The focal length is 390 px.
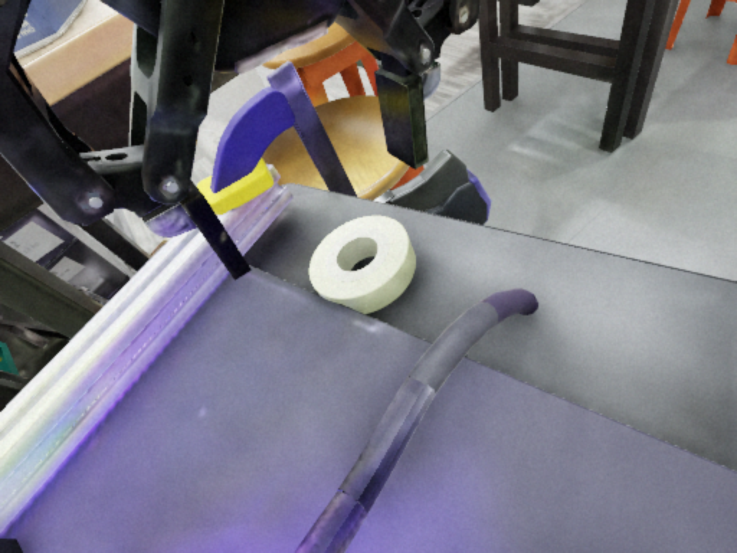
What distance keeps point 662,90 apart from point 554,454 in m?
1.84

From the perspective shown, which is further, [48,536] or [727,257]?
[727,257]

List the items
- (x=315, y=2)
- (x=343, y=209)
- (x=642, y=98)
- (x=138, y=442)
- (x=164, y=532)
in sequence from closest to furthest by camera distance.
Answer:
1. (x=315, y=2)
2. (x=164, y=532)
3. (x=138, y=442)
4. (x=343, y=209)
5. (x=642, y=98)

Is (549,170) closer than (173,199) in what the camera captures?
No

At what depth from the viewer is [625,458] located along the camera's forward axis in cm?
11.2

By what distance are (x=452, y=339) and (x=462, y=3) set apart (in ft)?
0.37

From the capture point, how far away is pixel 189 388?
0.580 feet

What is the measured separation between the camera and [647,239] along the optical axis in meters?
1.12

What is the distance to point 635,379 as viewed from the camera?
0.436ft

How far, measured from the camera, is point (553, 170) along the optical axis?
54.25 inches

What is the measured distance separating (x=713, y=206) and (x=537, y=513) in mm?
1410

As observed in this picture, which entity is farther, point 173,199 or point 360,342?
point 360,342

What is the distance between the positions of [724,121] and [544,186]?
0.60m

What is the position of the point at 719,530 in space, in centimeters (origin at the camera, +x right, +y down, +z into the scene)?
(8.7, 6.3, 9.7)

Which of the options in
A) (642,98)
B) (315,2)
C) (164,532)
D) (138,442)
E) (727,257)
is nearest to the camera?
(315,2)

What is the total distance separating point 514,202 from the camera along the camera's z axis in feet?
4.42

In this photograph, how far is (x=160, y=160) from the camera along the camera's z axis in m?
0.10

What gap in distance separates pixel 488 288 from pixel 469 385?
0.05 metres

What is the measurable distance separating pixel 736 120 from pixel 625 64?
497 mm

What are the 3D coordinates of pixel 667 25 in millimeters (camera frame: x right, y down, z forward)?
(825, -693, 1078)

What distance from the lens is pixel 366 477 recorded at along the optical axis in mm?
99

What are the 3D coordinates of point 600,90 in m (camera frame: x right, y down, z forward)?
(0.921, -0.738, 1.546)

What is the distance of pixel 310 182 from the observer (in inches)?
26.41
